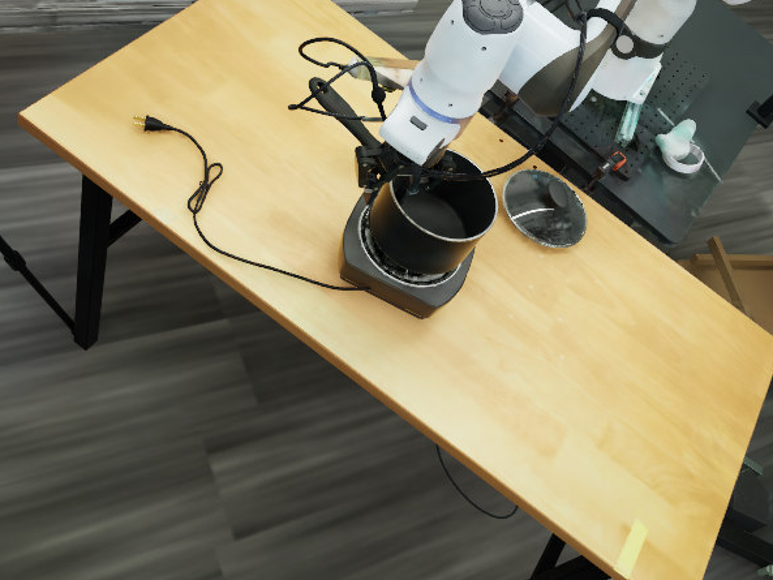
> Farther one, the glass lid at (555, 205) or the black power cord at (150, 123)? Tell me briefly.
The glass lid lies farther out.
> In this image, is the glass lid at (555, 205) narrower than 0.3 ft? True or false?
False.
